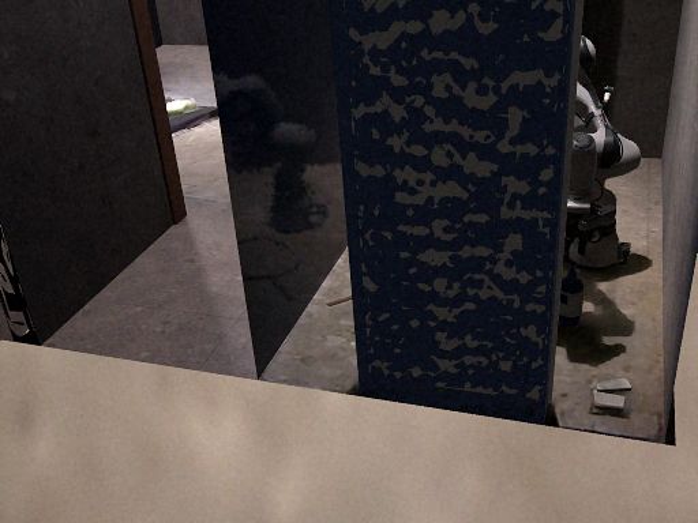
Of the two, the point at 291,298 and the point at 585,143, the one nearest the camera is the point at 585,143.
The point at 592,32 is at a depth of 3.17 meters.
From where the picture was taken, the point at 299,71 is about 2.26 meters away.
From the look of it, the point at 254,72 is 1.99 meters from the camera.
The vector from the point at 660,123 to the point at 276,278 has a length of 1.89 meters.
Along the camera's viewing axis, the point at 276,278 is 2.26 meters out.
